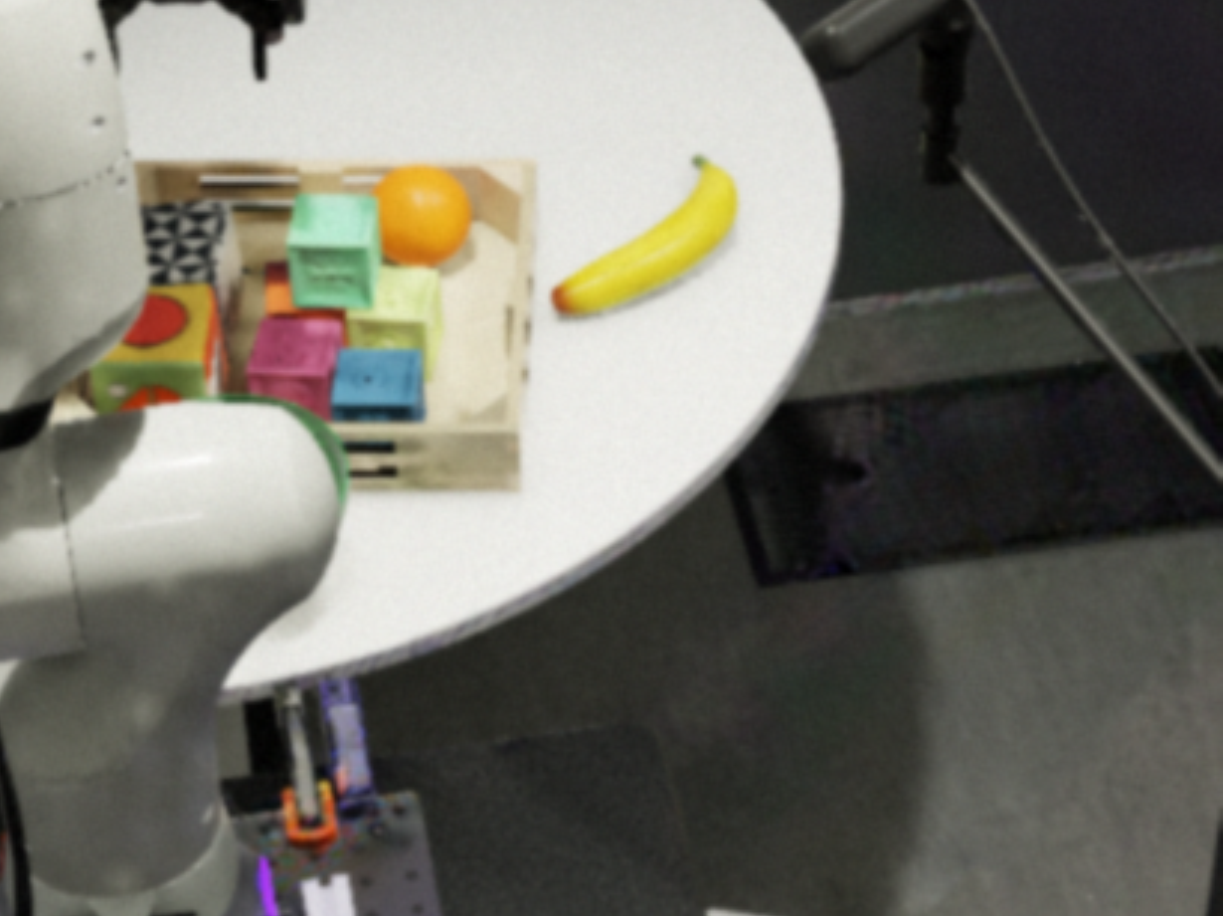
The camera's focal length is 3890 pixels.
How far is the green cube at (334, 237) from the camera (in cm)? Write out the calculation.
Actual size: about 7.4 cm
Endpoints: (334, 194), (334, 307)
Apparent size = 307 - 194 = 113 px
Distance from the camera = focal length * actual size / apparent size = 3890 * 7.4 / 113 = 254.7 cm
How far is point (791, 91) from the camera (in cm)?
277.4
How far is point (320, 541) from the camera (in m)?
1.813
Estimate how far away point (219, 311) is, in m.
2.554
